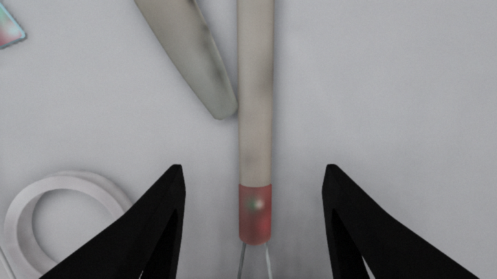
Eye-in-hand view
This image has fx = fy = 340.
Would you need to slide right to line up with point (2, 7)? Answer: nope
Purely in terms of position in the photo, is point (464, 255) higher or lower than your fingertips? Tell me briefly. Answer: In the photo, point (464, 255) appears lower than the fingertips.
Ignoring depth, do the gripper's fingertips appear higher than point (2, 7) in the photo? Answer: Nope.
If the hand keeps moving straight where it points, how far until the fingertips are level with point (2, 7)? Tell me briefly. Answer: Along the tool axis, point (2, 7) sits beyond the tool tip by 6.0 cm.
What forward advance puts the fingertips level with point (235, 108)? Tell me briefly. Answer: Point (235, 108) lies ahead of the gripper tips, along the gripper axis, by 3.3 cm.
